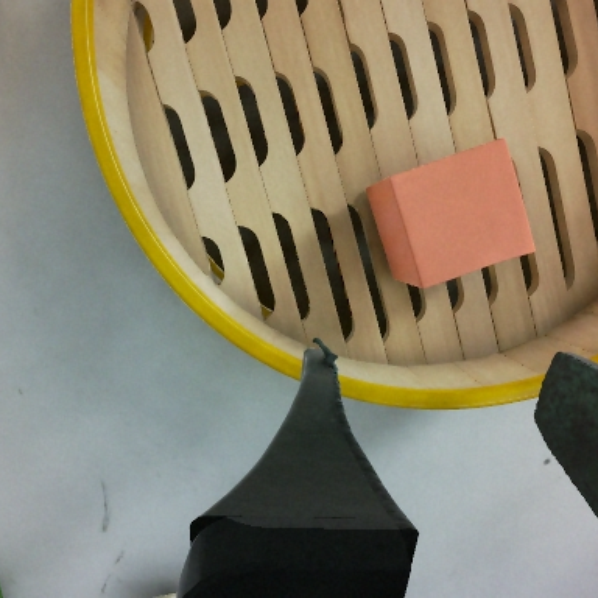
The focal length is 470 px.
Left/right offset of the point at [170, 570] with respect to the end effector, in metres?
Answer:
Left 0.088 m.
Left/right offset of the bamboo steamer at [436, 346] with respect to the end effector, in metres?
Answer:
Right 0.022 m.
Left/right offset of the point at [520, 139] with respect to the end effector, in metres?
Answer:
Right 0.048 m.
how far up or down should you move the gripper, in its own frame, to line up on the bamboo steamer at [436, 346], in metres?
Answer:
Down 0.023 m.
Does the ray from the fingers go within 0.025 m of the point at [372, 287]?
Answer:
Yes.
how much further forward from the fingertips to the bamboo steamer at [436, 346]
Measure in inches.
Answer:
2.2 in.
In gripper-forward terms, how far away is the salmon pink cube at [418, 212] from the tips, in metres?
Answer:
0.036 m.
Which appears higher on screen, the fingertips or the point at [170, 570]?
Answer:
The fingertips.
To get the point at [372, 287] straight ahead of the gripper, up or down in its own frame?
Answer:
Down.
